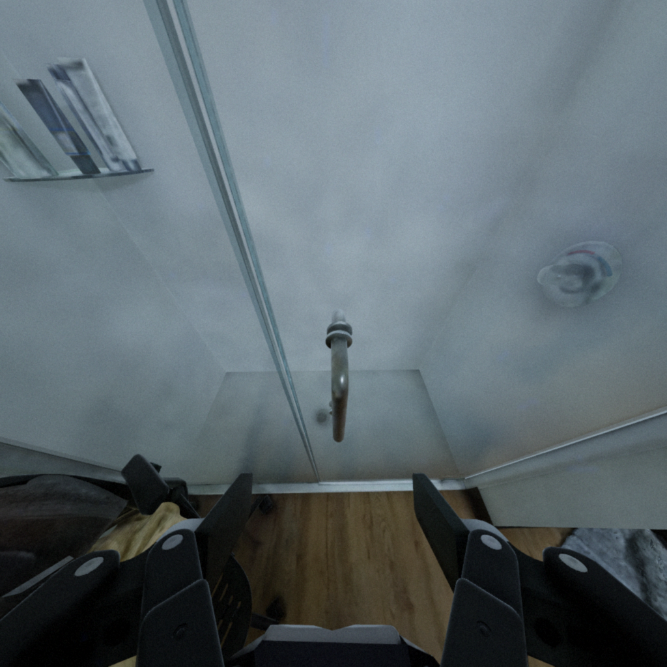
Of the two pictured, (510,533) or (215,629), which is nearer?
(215,629)

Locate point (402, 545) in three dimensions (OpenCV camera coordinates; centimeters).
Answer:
(31.8, 97.1, 88.5)

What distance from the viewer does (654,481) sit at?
0.427 metres

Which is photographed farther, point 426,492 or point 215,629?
point 426,492

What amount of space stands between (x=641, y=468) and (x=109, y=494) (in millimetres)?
1200

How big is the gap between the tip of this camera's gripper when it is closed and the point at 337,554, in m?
1.173

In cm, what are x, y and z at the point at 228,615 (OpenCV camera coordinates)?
(-25.7, 69.4, 47.5)

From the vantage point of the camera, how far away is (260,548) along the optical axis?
2.872ft

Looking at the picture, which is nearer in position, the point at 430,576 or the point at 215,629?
the point at 215,629

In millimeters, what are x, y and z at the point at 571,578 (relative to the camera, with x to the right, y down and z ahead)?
(62, 64, 51)

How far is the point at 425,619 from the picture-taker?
2.460 ft

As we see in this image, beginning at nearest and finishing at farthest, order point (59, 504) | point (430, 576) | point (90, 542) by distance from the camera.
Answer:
point (59, 504)
point (90, 542)
point (430, 576)

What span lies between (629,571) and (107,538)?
193.3cm

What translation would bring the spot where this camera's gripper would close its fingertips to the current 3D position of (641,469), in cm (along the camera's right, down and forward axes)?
(70.9, 22.6, 32.9)

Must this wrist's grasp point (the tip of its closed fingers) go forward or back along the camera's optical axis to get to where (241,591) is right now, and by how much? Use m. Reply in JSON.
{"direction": "forward", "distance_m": 0.378}

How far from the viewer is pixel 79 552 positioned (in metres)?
0.420

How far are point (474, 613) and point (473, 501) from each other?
1.375 m

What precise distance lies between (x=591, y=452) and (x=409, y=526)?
798mm

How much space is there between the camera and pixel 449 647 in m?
0.036

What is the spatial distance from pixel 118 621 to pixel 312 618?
4.085 ft

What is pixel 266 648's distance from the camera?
4.0 cm

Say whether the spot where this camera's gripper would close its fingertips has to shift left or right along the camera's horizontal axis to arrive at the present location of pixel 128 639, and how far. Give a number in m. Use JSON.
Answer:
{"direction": "left", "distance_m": 0.054}

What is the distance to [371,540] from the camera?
0.894 m

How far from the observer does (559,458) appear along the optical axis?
1.978 ft

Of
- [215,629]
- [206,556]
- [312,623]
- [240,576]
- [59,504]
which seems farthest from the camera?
[312,623]

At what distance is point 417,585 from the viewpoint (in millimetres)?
805

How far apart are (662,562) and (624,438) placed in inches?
39.04
